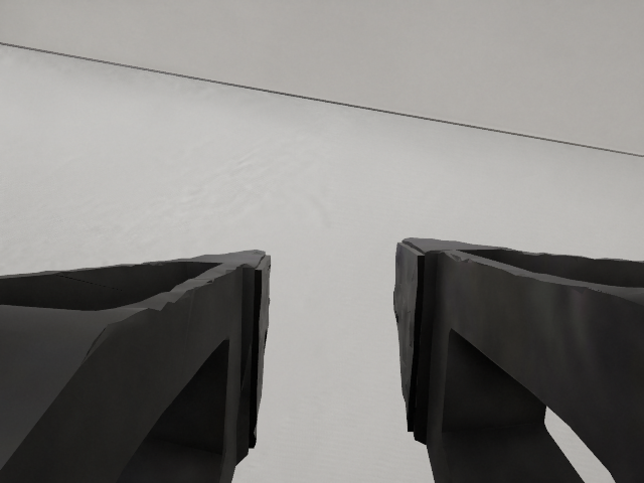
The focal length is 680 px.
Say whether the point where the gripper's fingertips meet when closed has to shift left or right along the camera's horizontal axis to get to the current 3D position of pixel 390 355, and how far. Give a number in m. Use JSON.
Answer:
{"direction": "right", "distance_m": 0.038}

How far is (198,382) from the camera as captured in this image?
7.2 cm

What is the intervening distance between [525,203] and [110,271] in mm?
426

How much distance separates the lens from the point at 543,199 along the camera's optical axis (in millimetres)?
461

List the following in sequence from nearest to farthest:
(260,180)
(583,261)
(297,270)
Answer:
1. (583,261)
2. (297,270)
3. (260,180)

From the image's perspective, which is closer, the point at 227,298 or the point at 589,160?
the point at 227,298

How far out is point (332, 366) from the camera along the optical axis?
380mm

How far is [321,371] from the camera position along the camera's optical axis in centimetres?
37.8

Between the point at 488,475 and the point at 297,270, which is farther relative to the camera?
the point at 297,270

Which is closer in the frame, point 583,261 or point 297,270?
point 583,261

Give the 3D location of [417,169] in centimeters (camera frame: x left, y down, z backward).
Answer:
(-6.5, -5.0, -46.5)

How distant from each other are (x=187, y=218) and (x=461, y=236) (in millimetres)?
176

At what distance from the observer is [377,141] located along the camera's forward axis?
1.560 ft

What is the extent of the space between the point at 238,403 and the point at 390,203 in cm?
37.4

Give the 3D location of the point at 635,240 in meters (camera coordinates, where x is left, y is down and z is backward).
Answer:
(-0.208, 0.000, -0.449)

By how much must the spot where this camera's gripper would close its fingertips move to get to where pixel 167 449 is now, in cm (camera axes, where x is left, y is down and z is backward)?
(1.9, 1.7, 2.6)

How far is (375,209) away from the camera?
443 mm

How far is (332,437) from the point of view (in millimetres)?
359

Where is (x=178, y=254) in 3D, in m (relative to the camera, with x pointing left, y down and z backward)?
(0.087, 0.008, -0.411)

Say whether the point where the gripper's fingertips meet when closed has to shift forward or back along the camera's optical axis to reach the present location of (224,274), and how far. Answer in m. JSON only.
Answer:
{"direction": "back", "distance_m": 0.035}

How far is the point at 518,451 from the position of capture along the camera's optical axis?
73 millimetres

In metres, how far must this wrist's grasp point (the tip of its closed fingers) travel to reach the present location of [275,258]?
0.317

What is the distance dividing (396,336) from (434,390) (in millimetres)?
320

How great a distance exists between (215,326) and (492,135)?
0.455 metres

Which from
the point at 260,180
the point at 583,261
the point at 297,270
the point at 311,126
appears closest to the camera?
the point at 583,261

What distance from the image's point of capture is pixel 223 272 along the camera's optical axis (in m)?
0.066

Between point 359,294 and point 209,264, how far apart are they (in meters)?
0.334
